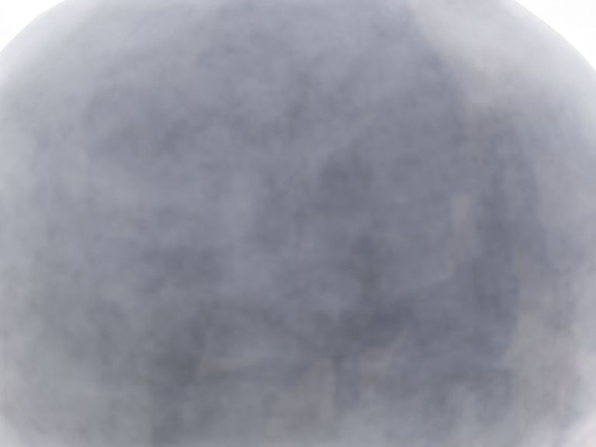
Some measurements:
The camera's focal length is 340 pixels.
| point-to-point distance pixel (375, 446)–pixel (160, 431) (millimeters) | 13 |
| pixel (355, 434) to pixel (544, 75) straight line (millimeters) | 31 |
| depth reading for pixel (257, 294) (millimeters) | 19 |
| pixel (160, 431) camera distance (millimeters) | 20 |
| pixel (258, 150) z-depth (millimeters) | 21 |
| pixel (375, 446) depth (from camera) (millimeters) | 20 |
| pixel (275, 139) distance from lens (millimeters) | 21 |
